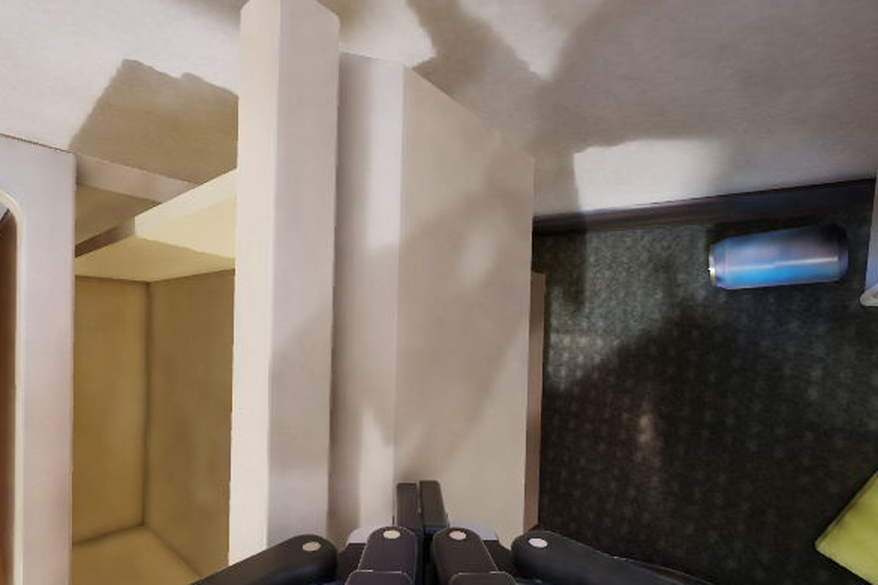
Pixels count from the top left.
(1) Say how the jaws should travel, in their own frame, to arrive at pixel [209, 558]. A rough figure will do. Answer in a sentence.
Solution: For the jaws to reach pixel [209, 558], they need to travel 19 cm left, 16 cm down and 28 cm forward.
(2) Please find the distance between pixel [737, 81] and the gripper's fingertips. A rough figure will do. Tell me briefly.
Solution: Right now, pixel [737, 81] is 33 cm from the gripper tips.
